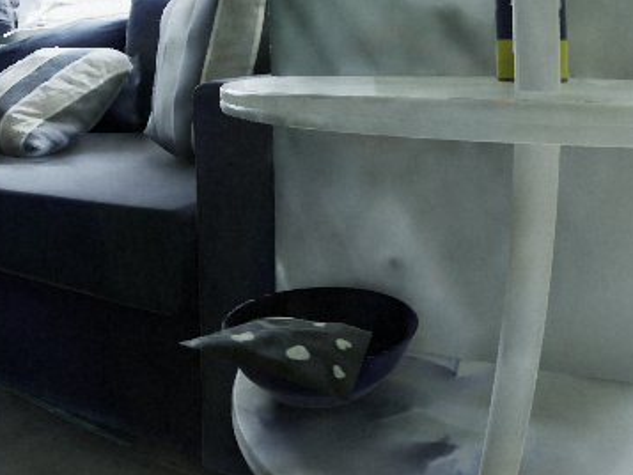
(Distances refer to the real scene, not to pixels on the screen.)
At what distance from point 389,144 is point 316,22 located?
13.7cm

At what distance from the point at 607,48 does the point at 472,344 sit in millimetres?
297

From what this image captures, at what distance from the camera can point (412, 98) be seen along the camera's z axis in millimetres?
298

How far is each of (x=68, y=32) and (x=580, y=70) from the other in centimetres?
158.9

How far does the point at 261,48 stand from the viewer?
1074 mm

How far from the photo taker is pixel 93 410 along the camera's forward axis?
108.1 centimetres

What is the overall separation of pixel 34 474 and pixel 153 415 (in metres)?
0.219

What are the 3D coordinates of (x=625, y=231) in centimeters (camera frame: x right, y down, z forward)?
(27.3, 0.0, 53.0)

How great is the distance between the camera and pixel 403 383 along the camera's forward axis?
579 mm

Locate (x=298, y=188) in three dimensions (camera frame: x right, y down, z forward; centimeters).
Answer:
(-1.8, -4.9, 65.8)

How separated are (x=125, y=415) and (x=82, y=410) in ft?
0.347

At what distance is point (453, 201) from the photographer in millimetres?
592

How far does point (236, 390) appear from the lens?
56.4 cm

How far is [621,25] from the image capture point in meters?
0.488

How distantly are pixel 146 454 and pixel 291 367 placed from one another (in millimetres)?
664

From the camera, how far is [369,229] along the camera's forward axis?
2.084 feet

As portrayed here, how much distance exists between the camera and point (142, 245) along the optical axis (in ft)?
2.856

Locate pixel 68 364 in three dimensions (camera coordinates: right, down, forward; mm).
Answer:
(-434, 235, 1081)
